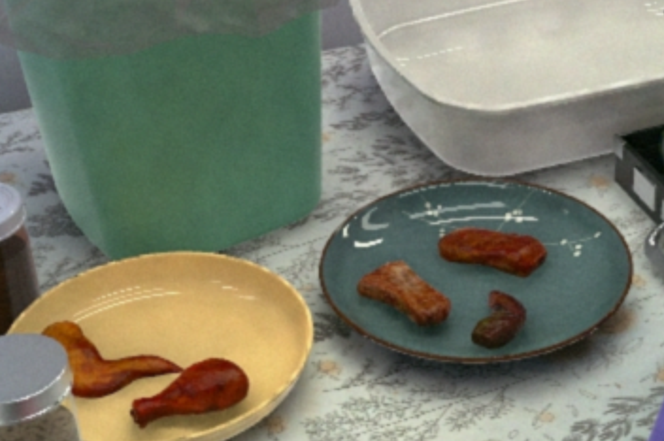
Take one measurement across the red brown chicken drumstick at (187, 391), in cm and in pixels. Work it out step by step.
Physical size ~ 7.3 cm
Edges: (132, 403), (248, 378)
Size in the image = sqrt((248 - 132)**2 + (403 - 378)**2) = 119 px
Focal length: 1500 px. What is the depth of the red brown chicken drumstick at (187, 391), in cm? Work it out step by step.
Depth = focal length * physical size / size in the image = 1500 * 7.3 / 119 = 92.0 cm
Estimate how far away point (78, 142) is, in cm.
102.8
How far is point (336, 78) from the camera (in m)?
1.322
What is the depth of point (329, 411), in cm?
94.7
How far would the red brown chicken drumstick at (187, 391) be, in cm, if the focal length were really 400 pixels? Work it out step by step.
Depth = focal length * physical size / size in the image = 400 * 7.3 / 119 = 24.5 cm
